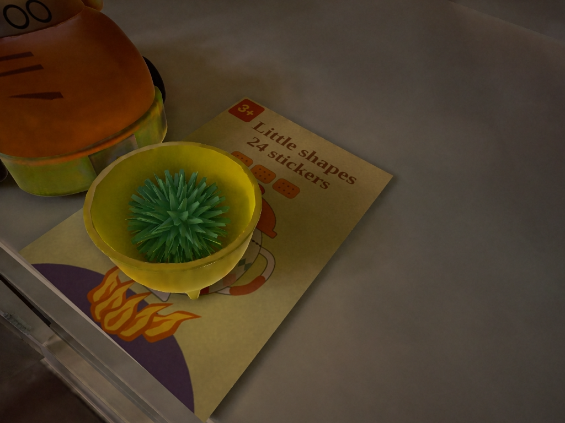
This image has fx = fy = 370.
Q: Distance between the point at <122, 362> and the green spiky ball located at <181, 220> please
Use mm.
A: 333 mm.
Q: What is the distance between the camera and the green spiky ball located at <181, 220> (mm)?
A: 135 mm.
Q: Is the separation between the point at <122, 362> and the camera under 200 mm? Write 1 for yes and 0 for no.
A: 0
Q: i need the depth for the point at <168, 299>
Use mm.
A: 145 mm.
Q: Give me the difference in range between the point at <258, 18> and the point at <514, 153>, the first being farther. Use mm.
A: 71 mm.
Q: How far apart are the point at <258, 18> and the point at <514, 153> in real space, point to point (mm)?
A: 212 mm.
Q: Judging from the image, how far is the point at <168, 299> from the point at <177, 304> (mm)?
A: 4 mm.
